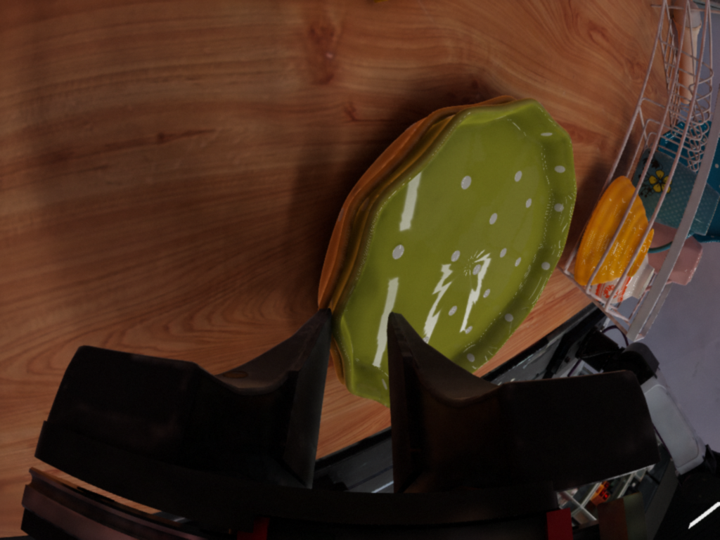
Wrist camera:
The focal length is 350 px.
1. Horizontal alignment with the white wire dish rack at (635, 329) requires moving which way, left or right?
right
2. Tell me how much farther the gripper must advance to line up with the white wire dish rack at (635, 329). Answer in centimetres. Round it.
4cm
